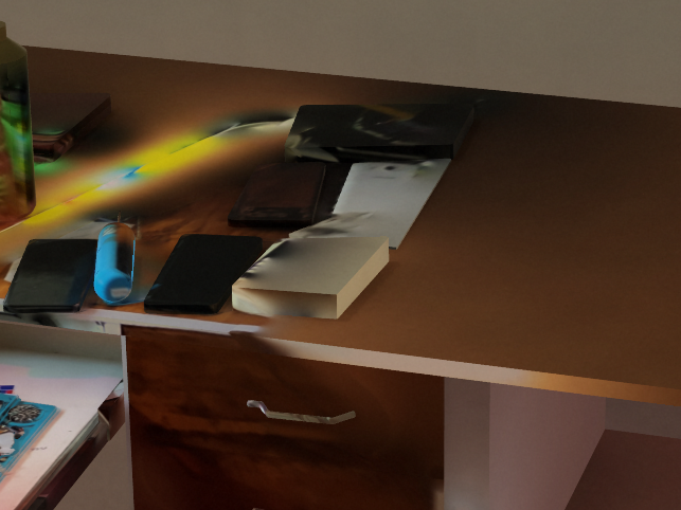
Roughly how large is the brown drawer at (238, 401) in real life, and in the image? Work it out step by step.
Real size ≈ 33.9 cm
Edge pixels: (128, 387), (444, 428)
Size in the image = √((444 − 128)² + (428 − 387)²) = 319 px
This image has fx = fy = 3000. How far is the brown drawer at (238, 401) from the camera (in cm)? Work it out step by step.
Distance = focal length × real size / size in the image = 3000 × 33.9 / 319 = 318.8 cm
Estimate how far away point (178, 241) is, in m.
3.244
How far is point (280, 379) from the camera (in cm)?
306.6
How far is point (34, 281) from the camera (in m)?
3.169
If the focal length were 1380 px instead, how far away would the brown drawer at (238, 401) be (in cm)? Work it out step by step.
Distance = focal length × real size / size in the image = 1380 × 33.9 / 319 = 146.7 cm
